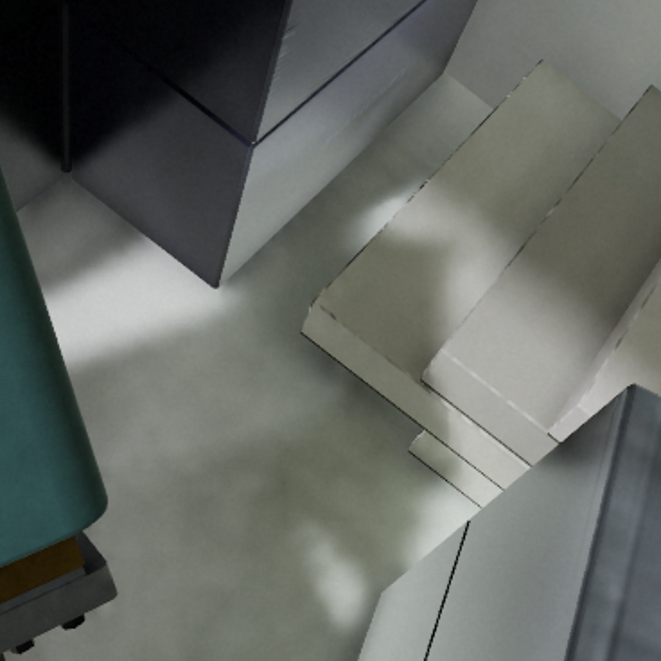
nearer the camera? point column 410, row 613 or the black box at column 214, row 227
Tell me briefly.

Looks like point column 410, row 613.

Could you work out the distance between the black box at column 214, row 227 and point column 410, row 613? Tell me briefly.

Somewhere around 0.159 m.

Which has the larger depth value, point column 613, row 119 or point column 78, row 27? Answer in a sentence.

The more distant is point column 613, row 119.

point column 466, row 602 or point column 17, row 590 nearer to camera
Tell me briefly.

Should be point column 17, row 590.

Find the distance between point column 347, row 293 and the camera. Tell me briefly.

Approximately 0.359 m.

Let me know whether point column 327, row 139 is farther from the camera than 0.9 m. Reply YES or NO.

NO

